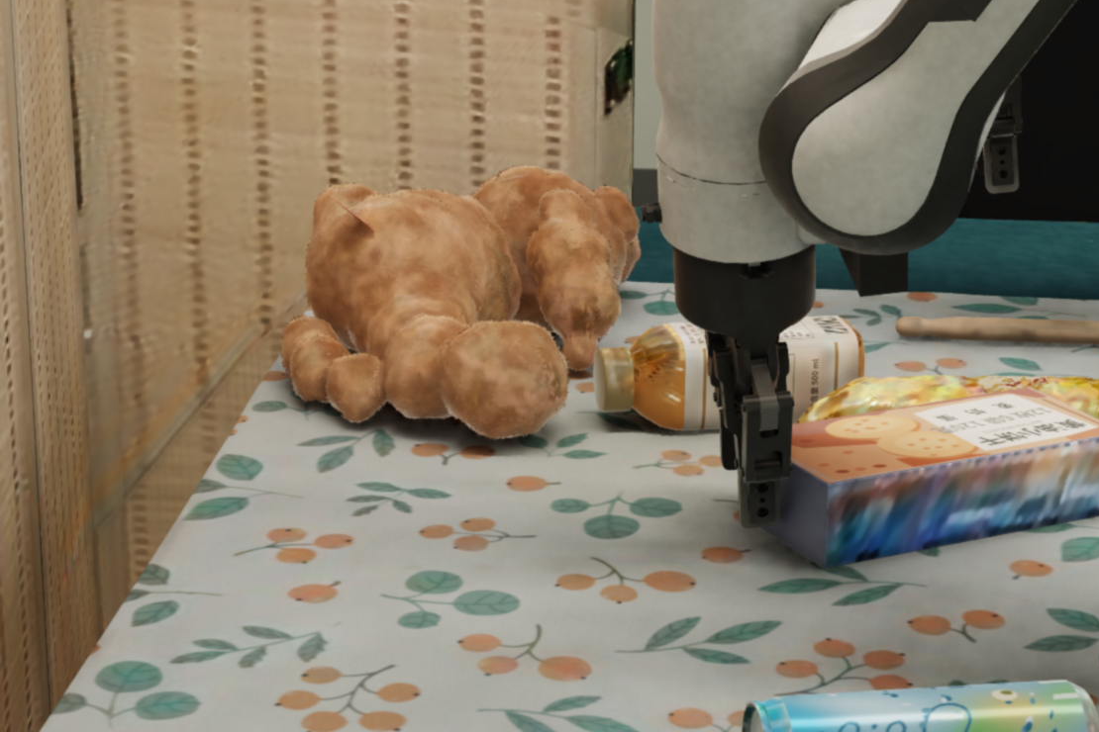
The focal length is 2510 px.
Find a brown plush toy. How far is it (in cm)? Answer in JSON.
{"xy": [480, 329], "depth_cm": 150.6}
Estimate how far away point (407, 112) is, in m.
2.147
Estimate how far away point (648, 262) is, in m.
1.939
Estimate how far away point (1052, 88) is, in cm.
279.8
